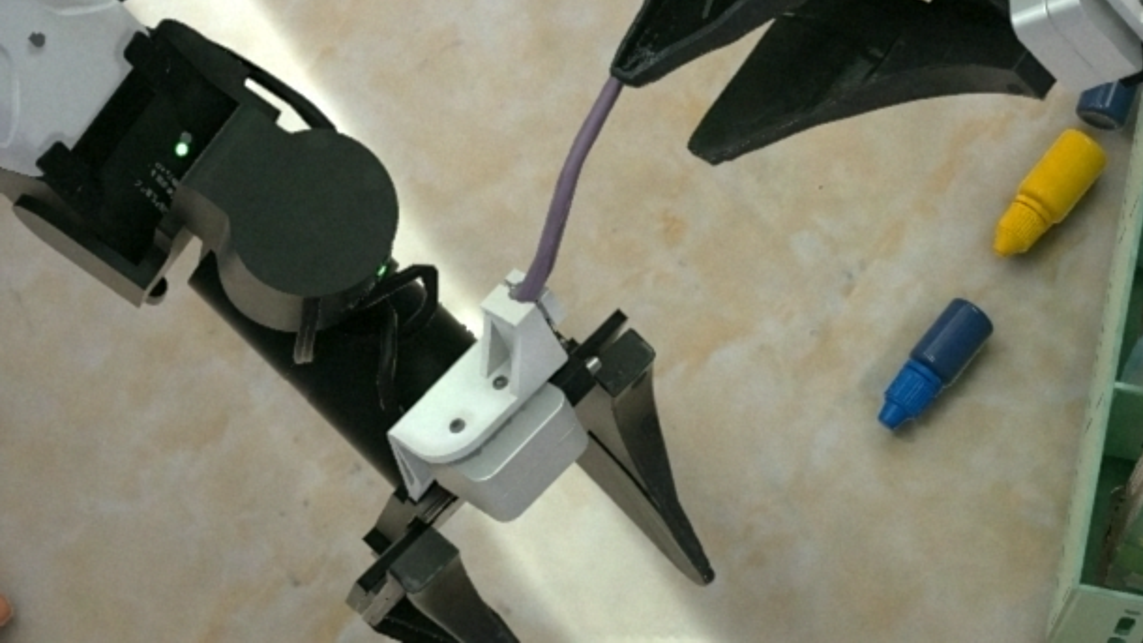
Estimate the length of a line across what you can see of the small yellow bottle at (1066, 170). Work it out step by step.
True size ≈ 3.4 cm
Edges: (1039, 204), (1092, 140)
Size in the image = √((1092 - 1039)² + (204 - 140)²) = 83 px
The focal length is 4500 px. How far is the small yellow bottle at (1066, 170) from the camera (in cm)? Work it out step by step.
Distance from the camera = focal length · true size / size in the image = 4500 · 3.4 / 83 = 184.3 cm
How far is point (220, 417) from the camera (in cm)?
177.9
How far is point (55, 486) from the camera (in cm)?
176.7
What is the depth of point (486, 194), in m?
1.814
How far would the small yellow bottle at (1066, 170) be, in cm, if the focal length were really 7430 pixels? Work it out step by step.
Distance from the camera = focal length · true size / size in the image = 7430 · 3.4 / 83 = 304.4 cm
